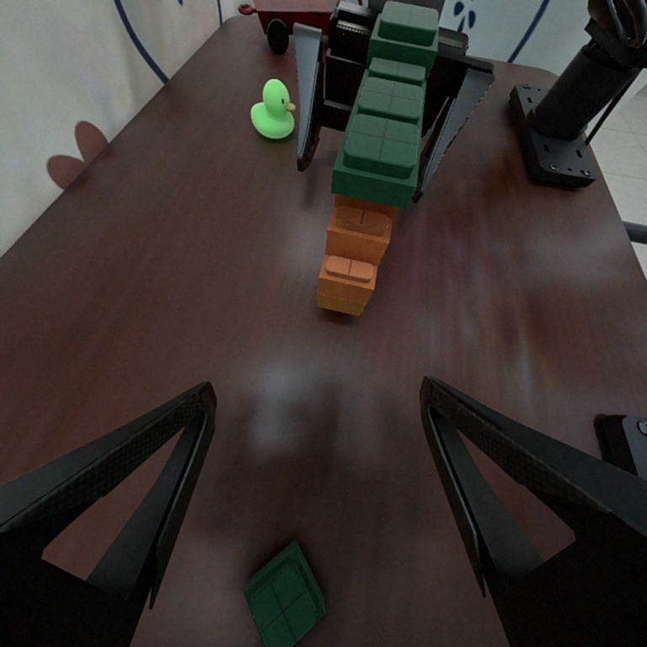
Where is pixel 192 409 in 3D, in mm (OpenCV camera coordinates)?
(-50, 32, 79)

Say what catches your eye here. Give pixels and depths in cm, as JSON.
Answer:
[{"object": "green toy block", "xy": [278, 599], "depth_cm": 10.7}, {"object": "green toy duck", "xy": [275, 92], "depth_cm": 21.9}]

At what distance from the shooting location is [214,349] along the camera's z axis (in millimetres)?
164

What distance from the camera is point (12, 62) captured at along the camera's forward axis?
174 mm

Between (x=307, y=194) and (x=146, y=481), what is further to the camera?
(x=307, y=194)

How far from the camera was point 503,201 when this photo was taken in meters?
0.243

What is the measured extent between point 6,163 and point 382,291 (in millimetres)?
346

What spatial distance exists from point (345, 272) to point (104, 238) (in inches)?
9.33

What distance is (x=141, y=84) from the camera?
0.261 m

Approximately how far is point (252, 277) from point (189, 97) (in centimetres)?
30.3

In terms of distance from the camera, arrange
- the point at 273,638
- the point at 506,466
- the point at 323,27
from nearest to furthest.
the point at 506,466, the point at 273,638, the point at 323,27

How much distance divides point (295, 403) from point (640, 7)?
0.317 meters

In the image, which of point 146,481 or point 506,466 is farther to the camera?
point 146,481

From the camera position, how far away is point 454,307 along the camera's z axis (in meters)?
0.189

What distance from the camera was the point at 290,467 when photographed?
13.9 cm

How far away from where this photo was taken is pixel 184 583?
0.117m

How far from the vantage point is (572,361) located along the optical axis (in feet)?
0.580

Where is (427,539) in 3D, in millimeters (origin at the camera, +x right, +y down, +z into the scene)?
(65, 134, 130)
